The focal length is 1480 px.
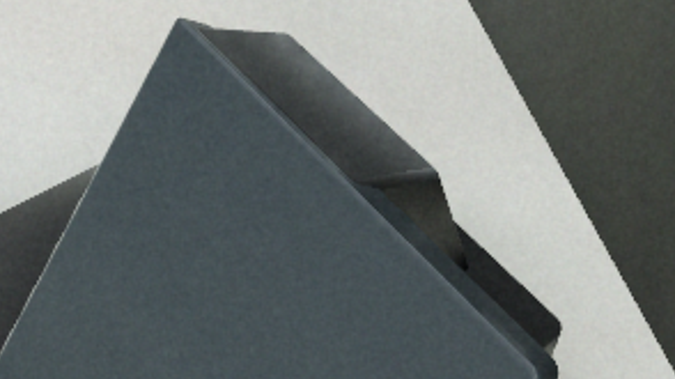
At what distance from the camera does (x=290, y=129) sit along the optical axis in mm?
134

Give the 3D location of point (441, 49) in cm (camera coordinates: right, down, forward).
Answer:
(1.8, -2.4, 25.3)

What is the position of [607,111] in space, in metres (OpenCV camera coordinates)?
(0.039, -0.011, 0.216)

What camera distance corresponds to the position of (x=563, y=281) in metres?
0.205

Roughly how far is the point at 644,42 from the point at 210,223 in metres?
0.092

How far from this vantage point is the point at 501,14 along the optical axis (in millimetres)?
255

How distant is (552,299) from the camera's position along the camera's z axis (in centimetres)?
20.1

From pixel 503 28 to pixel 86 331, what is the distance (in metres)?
0.131

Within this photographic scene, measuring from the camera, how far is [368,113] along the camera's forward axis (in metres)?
0.155

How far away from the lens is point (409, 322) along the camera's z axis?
0.398ft

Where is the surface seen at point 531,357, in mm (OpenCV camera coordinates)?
(15, 13, 116)

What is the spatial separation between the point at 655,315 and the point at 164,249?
0.280 ft

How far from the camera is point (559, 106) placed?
23.2 cm

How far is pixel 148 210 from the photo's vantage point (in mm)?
141

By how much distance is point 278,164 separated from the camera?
134 millimetres
